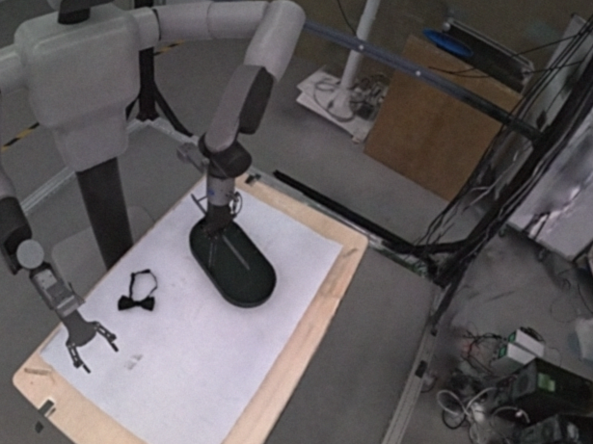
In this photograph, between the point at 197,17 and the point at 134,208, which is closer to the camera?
the point at 197,17

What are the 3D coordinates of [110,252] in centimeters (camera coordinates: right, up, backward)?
(-62.3, -10.9, -118.0)

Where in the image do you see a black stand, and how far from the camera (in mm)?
(255, 280), 1016 mm

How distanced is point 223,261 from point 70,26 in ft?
2.306

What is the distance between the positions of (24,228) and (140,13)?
1.757 feet

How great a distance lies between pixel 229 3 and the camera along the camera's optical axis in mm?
726

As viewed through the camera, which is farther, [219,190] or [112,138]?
[112,138]

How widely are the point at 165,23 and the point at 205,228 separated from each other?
0.476m

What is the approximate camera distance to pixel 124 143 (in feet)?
2.934

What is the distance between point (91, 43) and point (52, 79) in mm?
104

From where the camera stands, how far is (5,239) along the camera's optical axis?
2.038ft

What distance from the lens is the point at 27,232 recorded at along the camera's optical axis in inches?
26.54

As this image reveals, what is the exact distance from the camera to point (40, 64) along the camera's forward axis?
1.848ft

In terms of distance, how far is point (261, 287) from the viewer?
1.008 meters

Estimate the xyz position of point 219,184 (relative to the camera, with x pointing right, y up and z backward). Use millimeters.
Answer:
(-145, 70, -707)

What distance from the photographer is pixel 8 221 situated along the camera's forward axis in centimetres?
64.4

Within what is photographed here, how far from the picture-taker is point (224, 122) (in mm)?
635

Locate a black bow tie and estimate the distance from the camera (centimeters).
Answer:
(122, 304), 90.8 centimeters

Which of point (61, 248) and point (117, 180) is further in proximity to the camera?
point (61, 248)
